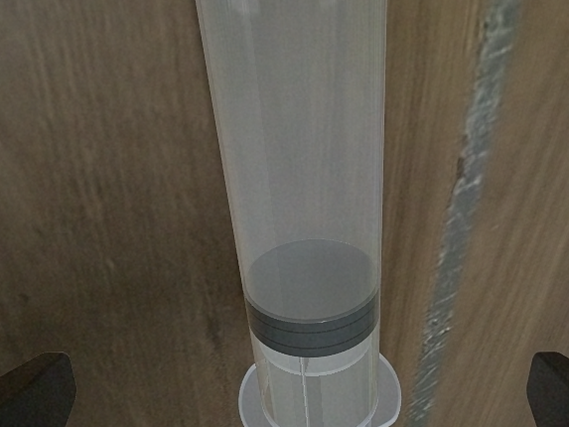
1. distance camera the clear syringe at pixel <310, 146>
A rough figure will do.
12cm
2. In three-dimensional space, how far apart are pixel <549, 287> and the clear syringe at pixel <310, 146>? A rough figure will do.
25cm
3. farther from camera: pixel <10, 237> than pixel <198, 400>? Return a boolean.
false
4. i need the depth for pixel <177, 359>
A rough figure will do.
20cm
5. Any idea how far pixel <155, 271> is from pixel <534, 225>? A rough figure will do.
20cm
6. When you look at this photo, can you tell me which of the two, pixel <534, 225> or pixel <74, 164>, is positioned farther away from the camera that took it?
pixel <534, 225>
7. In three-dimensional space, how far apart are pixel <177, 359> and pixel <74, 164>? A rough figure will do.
9cm
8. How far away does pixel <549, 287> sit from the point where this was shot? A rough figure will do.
30cm
